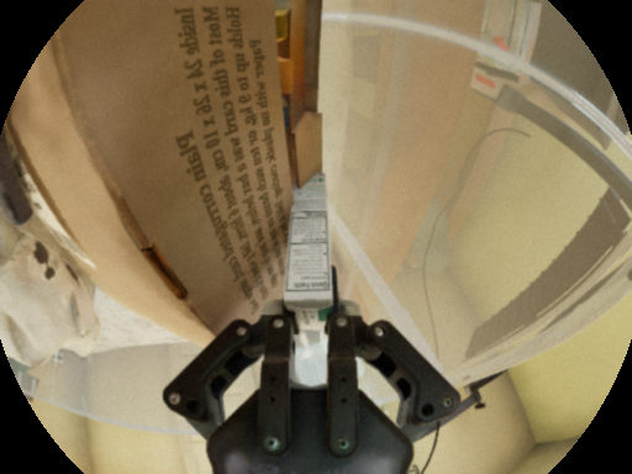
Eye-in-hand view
(1) distance camera the small white carton @ x=306, y=227
Solution: 13.3 centimeters.
(2) How far back from the lens is the spot at pixel x=306, y=6?
Solution: 8.0 centimeters.
(3) How far away from the viewer does the spot at pixel x=251, y=46 sit?
Solution: 6.5 centimeters.
(4) From the camera, how far is the spot at pixel x=253, y=57?
Solution: 7.0 centimeters.
(5) From where this photo was taken, how far away is the spot at pixel x=206, y=205?
Solution: 8.4 centimeters.
(6) From the camera, how far is the spot at pixel x=201, y=206?
Solution: 8.2 centimeters.
